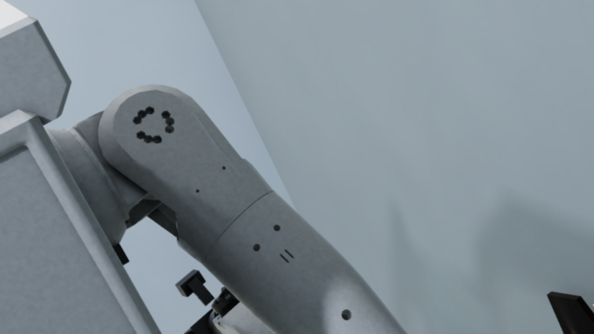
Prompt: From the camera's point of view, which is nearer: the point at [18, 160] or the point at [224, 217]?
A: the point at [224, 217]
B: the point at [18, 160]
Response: B: the point at [18, 160]

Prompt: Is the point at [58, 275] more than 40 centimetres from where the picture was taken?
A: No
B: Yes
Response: B: Yes

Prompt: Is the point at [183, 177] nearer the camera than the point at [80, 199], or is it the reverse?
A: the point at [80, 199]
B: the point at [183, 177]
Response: A: the point at [80, 199]

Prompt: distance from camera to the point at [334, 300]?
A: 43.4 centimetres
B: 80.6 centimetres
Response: B: 80.6 centimetres

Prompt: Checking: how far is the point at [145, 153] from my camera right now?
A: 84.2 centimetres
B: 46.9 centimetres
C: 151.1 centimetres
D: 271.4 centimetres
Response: A: 84.2 centimetres

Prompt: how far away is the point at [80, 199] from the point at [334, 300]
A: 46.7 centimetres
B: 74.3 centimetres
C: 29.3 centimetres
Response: C: 29.3 centimetres

